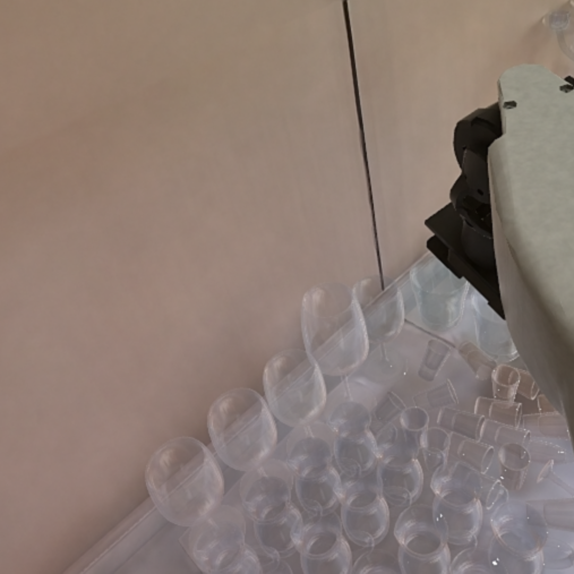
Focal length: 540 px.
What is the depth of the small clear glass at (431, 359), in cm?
74.6
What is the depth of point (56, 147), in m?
0.408
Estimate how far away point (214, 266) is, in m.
0.564
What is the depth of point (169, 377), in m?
0.571
